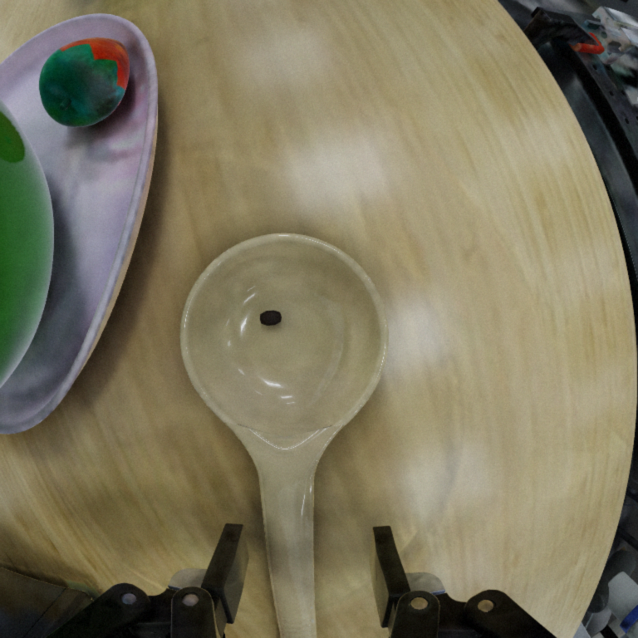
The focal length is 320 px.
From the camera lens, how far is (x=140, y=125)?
0.107m

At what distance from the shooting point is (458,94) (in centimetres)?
11.0

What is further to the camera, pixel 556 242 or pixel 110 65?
pixel 556 242

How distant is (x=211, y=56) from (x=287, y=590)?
0.248 m

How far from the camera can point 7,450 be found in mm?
119

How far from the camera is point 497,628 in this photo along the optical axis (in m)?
0.043

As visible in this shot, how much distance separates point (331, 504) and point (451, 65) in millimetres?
211

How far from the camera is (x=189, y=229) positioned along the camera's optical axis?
11.3 centimetres

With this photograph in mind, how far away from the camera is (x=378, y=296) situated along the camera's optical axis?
0.306 feet

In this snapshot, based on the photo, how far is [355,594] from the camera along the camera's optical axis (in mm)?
124

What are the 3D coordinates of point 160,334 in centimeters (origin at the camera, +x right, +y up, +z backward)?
(-6.3, -0.6, -11.5)

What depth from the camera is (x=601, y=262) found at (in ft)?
0.376

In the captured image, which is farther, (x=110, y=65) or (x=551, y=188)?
(x=551, y=188)

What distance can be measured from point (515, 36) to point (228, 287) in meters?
0.214

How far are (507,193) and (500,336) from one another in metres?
0.062

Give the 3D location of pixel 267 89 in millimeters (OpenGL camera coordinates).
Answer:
(-22, 99, -110)

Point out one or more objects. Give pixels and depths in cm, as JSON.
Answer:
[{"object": "spoon", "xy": [330, 296], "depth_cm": 11.0}, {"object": "toy strawberry", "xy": [95, 90], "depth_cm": 8.2}]
